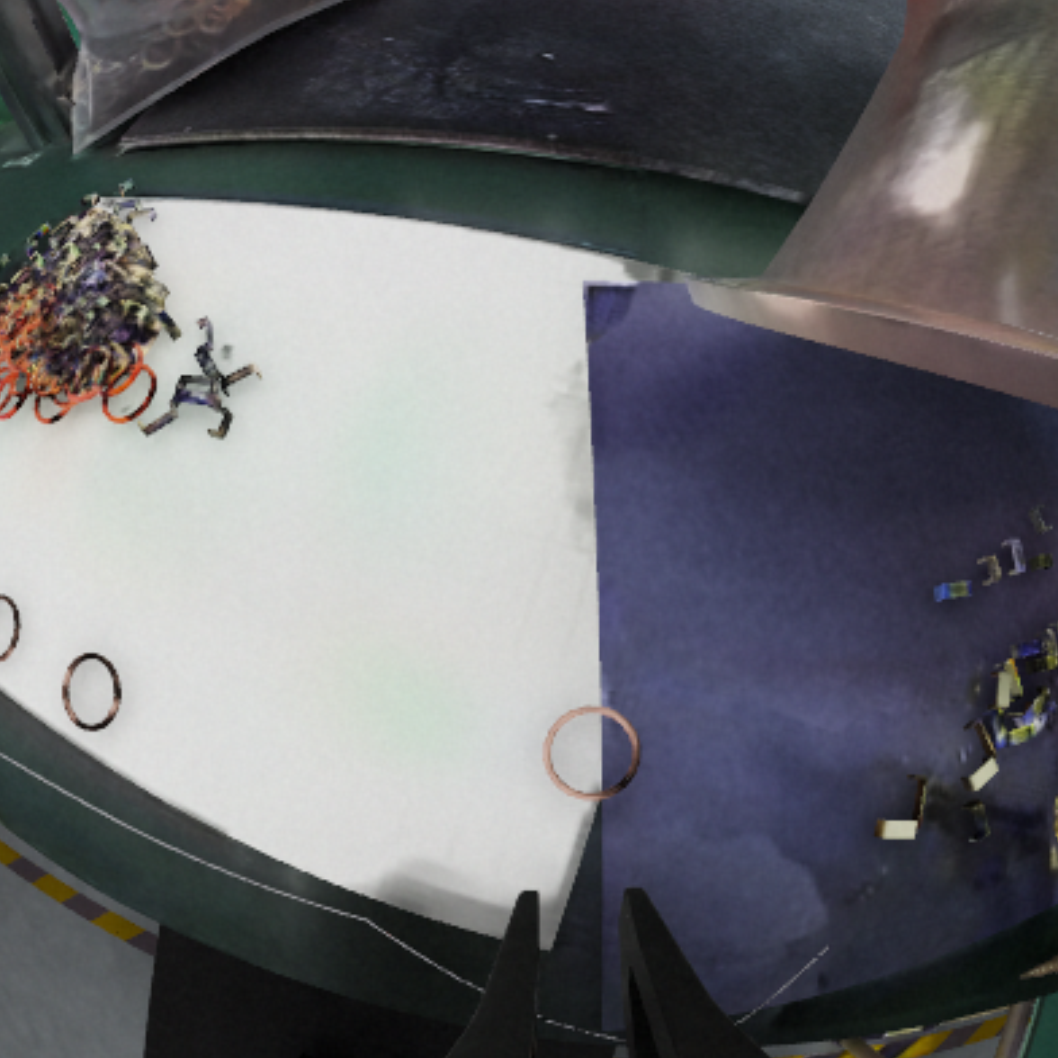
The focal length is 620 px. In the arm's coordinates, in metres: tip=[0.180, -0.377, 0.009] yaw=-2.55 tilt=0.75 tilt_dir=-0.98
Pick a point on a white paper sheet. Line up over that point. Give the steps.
White paper sheet: pixel (408, 543)
Spot straight below the gripper: (569, 865)
Offset right in the picture ≈ -0.042 m
Offset up in the picture ≈ 0.084 m
Picture right, in the arm's axes = (cos(yaw), sin(yaw)) = (cos(-2.55), sin(-2.55)) = (-0.830, -0.558)
Picture up, in the arm's axes = (-sin(yaw), cos(yaw)) = (0.558, -0.830)
Move = offset right · picture right + offset up · picture up = -0.042 · (-0.830, -0.558) + 0.084 · (0.558, -0.830) = (0.082, -0.046) m
Target = tip + move = (0.180, -0.377) + (0.082, -0.046) = (0.262, -0.423) m
Length of the move = √(0.082² + (-0.046)²) = 0.094 m
Lined up already (within 0.02 m)? 0.094 ≥ 0.02, so no
